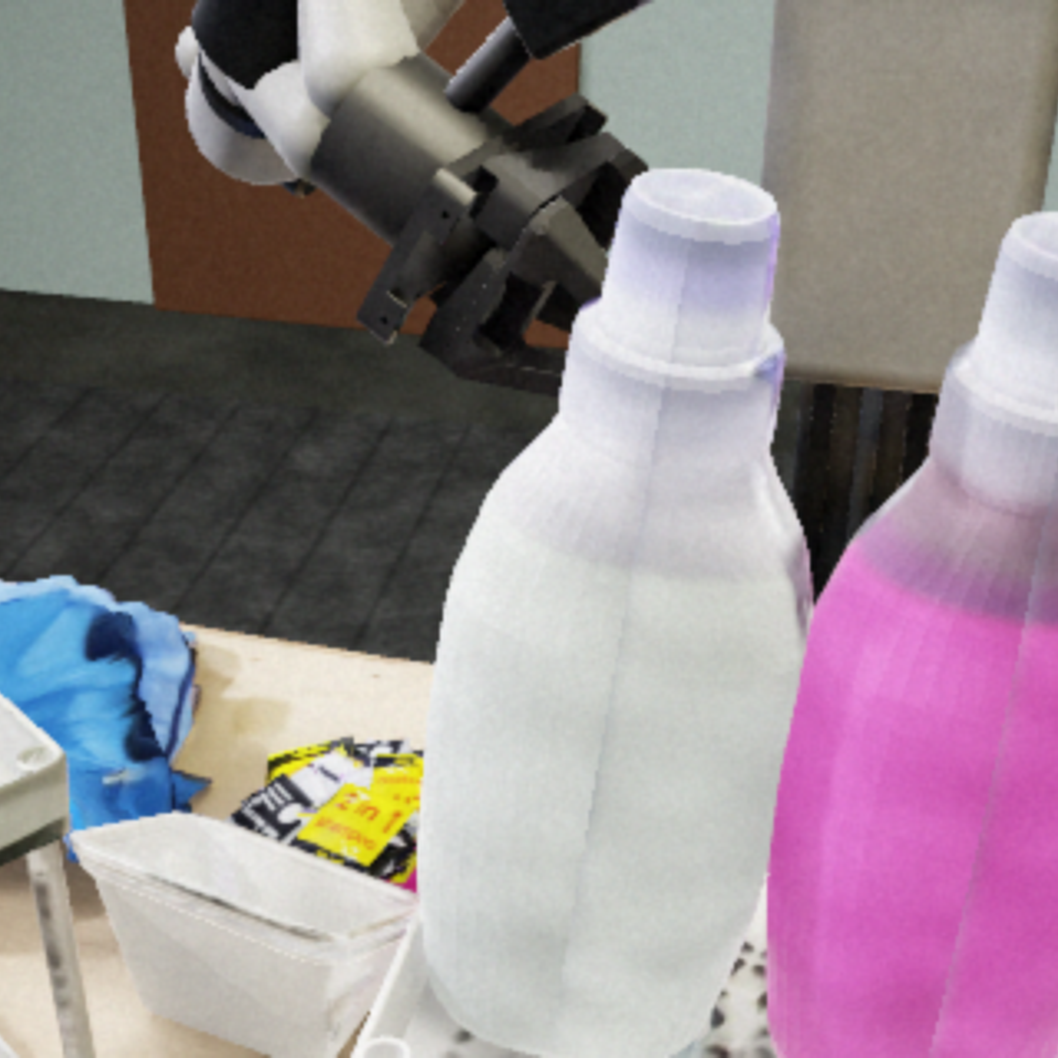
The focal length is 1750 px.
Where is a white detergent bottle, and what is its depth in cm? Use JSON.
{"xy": [613, 729], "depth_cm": 42.9}
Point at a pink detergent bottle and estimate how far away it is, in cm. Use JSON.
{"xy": [930, 639], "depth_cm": 40.5}
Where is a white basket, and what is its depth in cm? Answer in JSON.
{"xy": [170, 986], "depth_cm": 82.1}
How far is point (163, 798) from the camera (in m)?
0.91
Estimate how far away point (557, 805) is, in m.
0.44
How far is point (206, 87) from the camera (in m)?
0.78
